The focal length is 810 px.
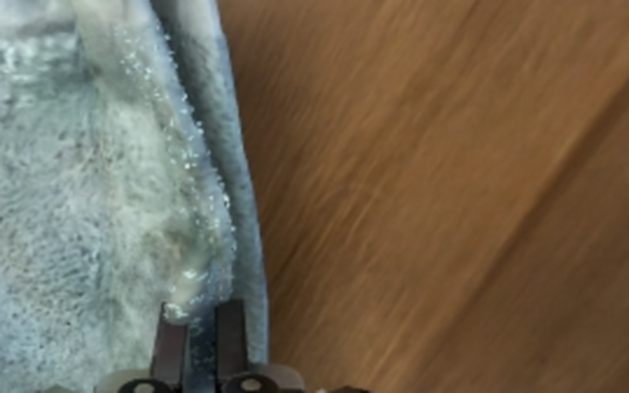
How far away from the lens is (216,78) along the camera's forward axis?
0.596ft

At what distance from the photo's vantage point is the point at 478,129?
22.0cm

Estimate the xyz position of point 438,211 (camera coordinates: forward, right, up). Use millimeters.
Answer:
(230, 34, -5)

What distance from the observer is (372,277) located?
0.792 feet

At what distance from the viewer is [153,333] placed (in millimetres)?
212

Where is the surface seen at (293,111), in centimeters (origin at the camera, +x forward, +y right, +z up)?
(23.0, -0.6, 2.4)

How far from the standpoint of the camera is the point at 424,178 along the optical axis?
0.747 feet

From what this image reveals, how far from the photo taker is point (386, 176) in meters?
0.230

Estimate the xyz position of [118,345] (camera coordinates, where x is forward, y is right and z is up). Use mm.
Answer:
(220, -55, -42)

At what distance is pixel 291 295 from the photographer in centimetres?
25.0

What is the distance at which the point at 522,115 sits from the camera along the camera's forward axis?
21.6cm

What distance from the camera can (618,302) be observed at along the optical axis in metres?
0.227
